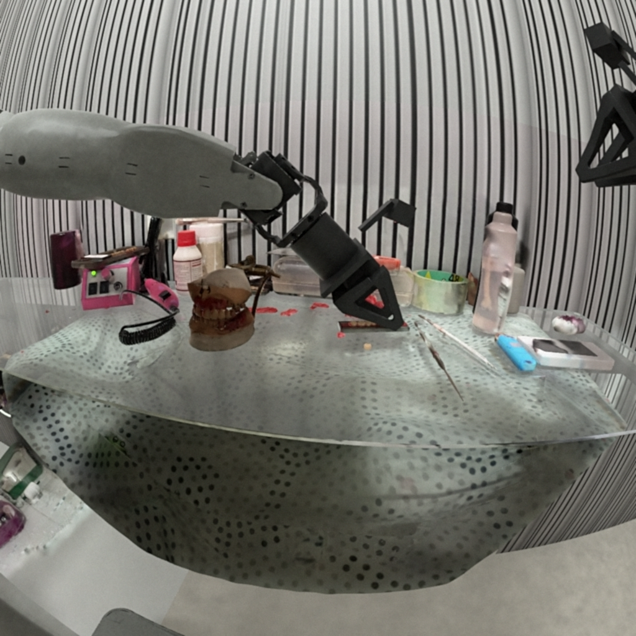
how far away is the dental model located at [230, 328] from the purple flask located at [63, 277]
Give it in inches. 17.8
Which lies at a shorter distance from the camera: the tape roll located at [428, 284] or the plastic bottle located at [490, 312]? plastic bottle
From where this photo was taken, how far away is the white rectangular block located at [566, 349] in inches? 12.4
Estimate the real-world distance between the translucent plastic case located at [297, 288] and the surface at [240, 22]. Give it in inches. 20.4
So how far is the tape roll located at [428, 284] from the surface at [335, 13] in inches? 20.0
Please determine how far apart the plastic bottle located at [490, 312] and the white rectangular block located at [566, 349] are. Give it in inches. 4.3
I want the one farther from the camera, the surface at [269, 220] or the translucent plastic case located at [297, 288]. translucent plastic case located at [297, 288]
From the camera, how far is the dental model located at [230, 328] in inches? 12.6
